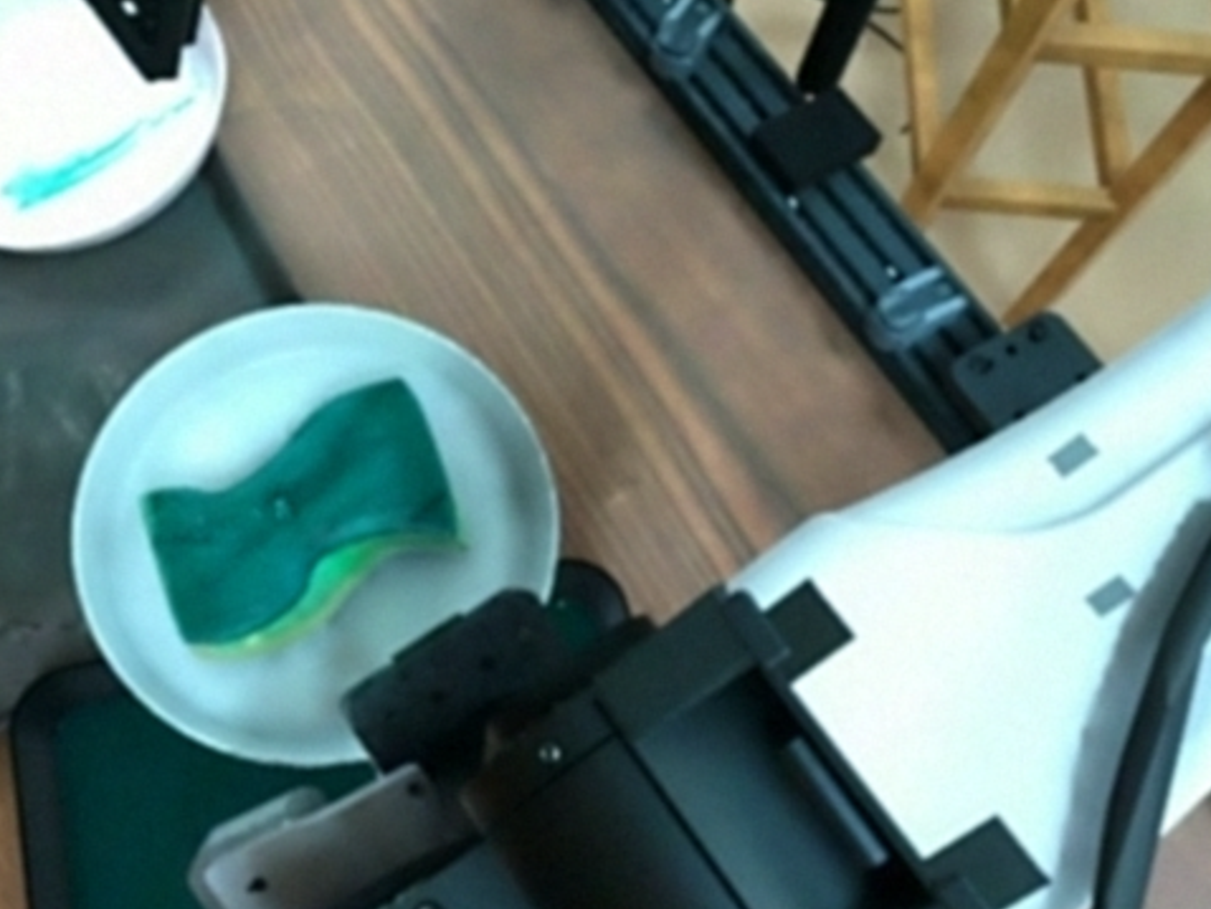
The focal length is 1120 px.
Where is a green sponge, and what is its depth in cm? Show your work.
Location: (315, 510)
Edges: (165, 594), (440, 458)
Span in the image = sqrt((440 - 165)^2 + (594 - 458)^2) = 307 px
Physical span ≈ 11.2 cm
Depth = focal length * physical span / span in the image = 1120 * 11.2 / 307 = 40.9 cm
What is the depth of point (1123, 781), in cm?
13.1
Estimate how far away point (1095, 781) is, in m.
0.139
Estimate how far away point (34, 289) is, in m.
0.585
